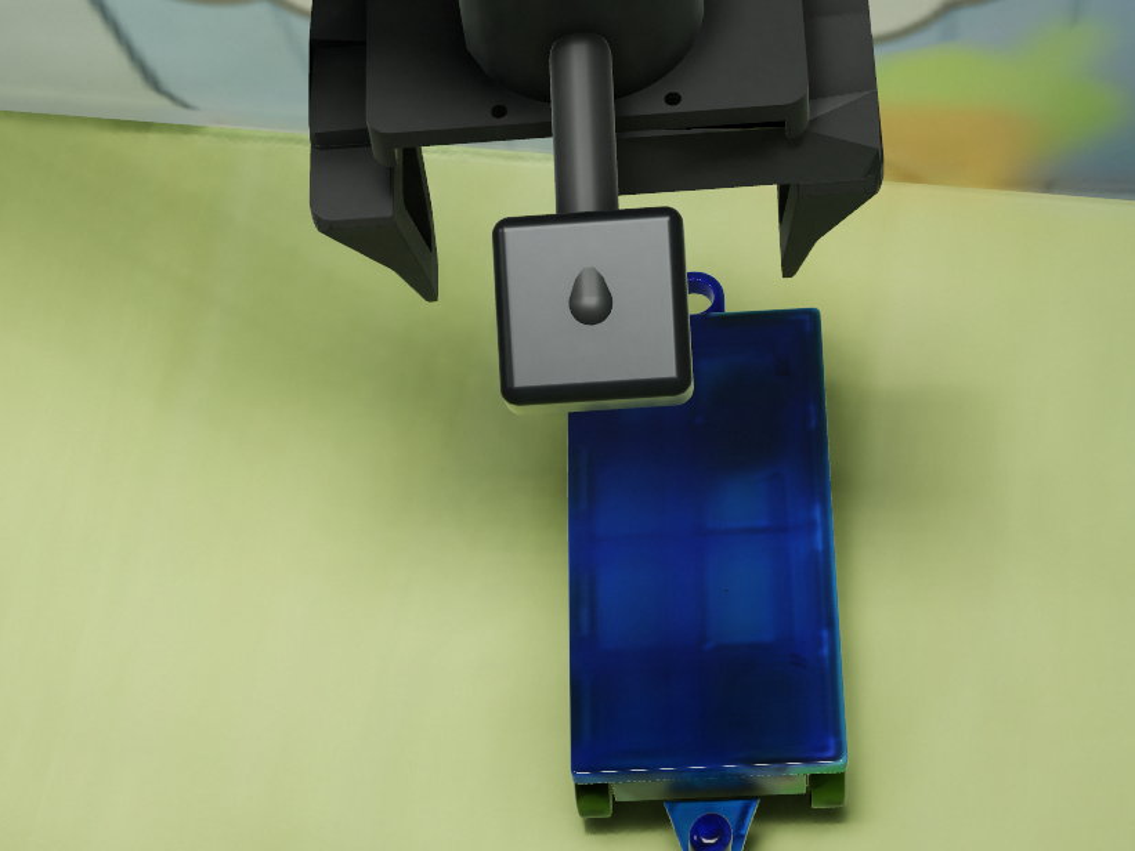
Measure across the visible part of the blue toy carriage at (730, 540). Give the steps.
True size ≈ 7.4 cm
Edges: (568, 547), (833, 536)
Size in the image = √((833 - 568)² + (547 - 536)²) = 265 px
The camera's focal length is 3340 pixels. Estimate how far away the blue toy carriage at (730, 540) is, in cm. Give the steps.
Distance from the camera = focal length · true size / size in the image = 3340 · 7.4 / 265 = 93.3 cm
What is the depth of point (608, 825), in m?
0.935
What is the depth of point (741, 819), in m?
0.901
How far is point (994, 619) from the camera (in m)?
0.955
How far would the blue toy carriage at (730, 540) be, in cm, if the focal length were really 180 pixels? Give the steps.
Distance from the camera = focal length · true size / size in the image = 180 · 7.4 / 265 = 5.0 cm
